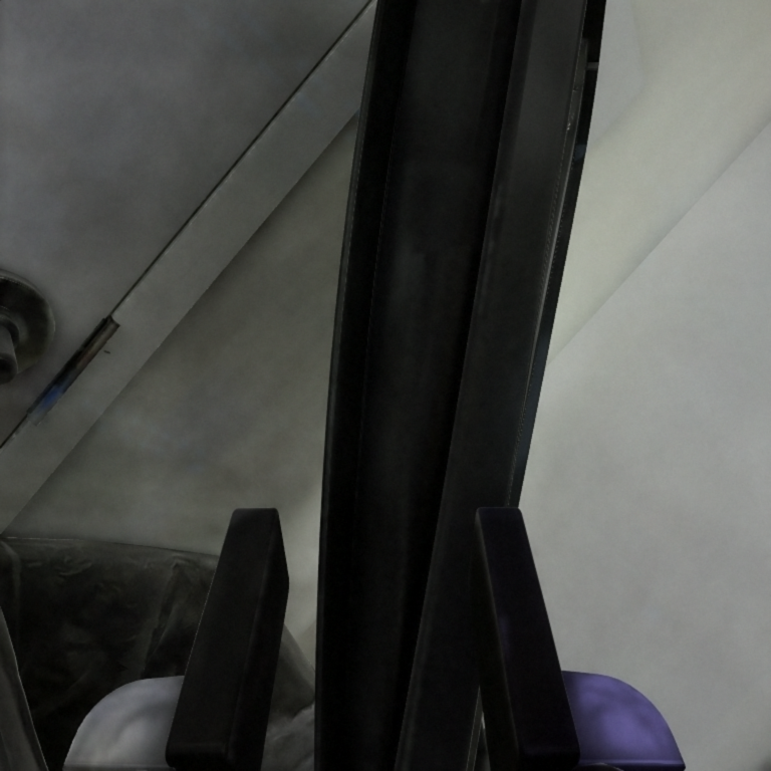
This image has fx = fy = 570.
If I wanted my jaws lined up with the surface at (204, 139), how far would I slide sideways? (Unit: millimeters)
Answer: Left: 136 mm
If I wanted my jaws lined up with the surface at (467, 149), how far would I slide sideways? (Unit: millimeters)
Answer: Right: 25 mm
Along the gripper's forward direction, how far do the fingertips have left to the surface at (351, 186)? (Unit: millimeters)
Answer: About 89 mm
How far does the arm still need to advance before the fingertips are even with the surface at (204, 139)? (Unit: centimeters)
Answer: About 39.7 cm
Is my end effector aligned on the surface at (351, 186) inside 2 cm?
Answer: No
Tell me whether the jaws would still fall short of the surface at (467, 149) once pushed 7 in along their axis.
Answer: No
